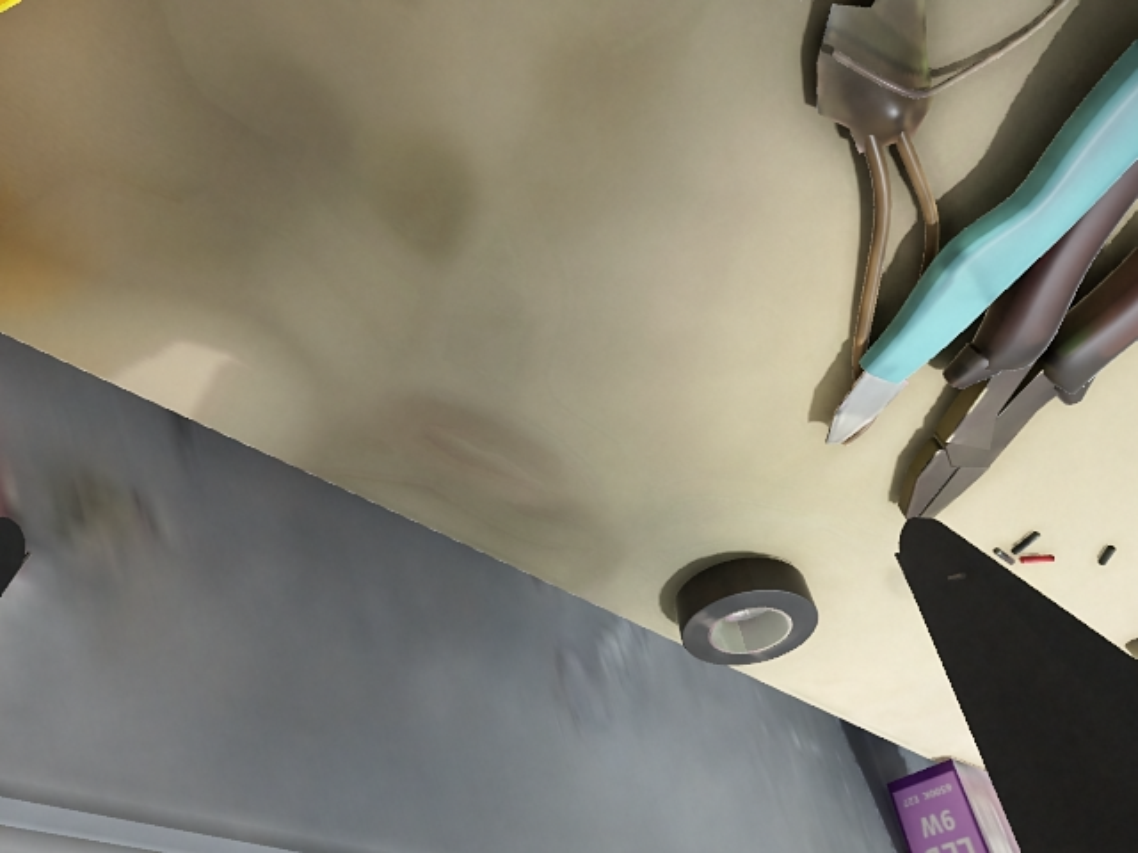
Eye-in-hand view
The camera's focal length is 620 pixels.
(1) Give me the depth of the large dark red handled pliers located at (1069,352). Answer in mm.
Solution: About 211 mm.
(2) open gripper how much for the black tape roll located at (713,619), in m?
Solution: About 0.063 m.
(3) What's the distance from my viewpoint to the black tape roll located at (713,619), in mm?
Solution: About 293 mm.
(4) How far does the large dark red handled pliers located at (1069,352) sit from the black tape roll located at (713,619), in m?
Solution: About 0.175 m.
